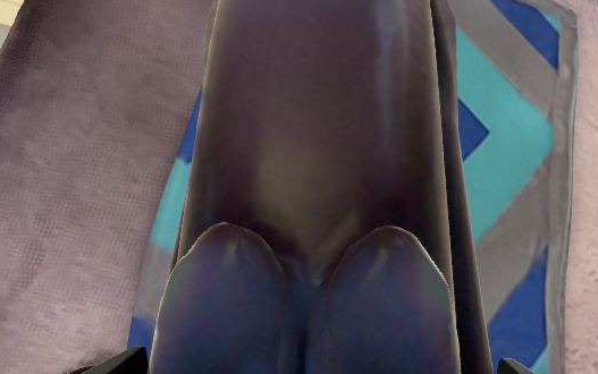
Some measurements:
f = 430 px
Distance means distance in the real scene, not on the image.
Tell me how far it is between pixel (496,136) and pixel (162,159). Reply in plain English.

Looks like 9.5 inches.

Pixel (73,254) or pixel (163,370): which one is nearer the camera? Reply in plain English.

Pixel (163,370), by the look of it.

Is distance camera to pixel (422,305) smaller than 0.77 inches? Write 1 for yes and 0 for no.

0

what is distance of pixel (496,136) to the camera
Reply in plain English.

12.3 inches from the camera.

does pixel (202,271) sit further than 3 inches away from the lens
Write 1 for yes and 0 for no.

0

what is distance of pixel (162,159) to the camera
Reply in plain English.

Estimated at 11.7 inches.

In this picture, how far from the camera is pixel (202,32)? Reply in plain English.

I'd say 12.6 inches.

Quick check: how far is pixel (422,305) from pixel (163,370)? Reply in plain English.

Around 0.9 inches.

